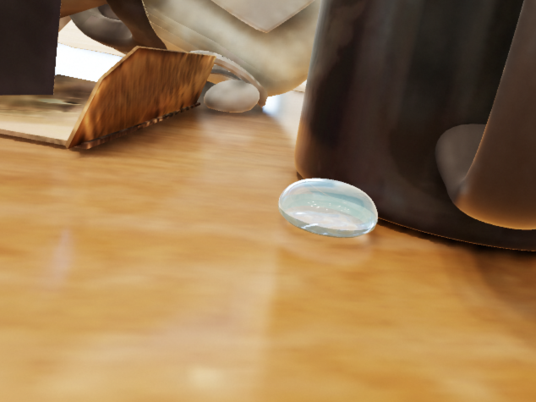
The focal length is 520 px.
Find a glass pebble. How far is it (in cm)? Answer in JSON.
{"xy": [330, 206], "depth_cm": 9.4}
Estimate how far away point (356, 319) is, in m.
0.071
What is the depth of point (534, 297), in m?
0.087
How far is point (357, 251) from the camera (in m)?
0.094
